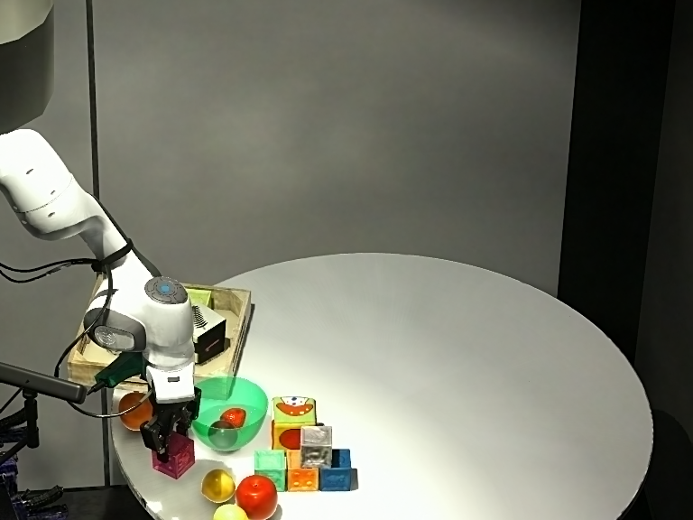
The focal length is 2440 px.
(1) Report the depth value at the red fruit located at column 251, row 495. (in feet)
Solution: 13.8
(2) I need the width of the grey block located at column 314, row 445. (in feet)
Solution: 0.2
(3) What distance separates the yellow fruit located at column 221, row 491 from the blue block located at column 329, row 483? (in feet)
Solution: 0.6
(4) Hey, how wide's the yellow fruit located at column 221, row 491? (in feet)
Solution: 0.2
(5) Where along the depth axis is the grey block located at column 314, row 445, counting from the camera? (in feet)
Solution: 14.0
